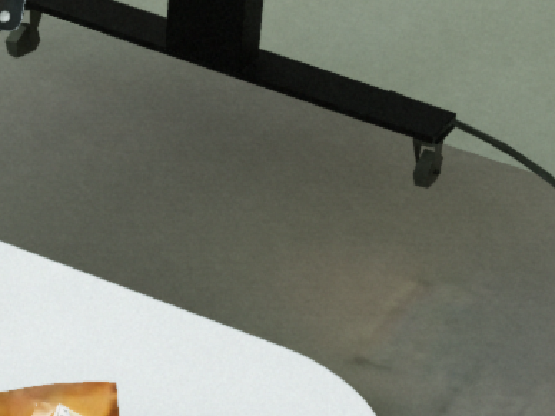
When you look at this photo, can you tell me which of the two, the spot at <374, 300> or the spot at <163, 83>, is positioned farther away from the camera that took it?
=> the spot at <163, 83>
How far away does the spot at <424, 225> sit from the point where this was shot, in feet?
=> 8.0ft
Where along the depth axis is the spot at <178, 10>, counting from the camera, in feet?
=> 8.3ft
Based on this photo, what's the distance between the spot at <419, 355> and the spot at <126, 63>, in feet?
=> 2.2ft
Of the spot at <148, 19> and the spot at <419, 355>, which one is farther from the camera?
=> the spot at <148, 19>
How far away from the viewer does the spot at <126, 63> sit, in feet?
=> 8.8ft
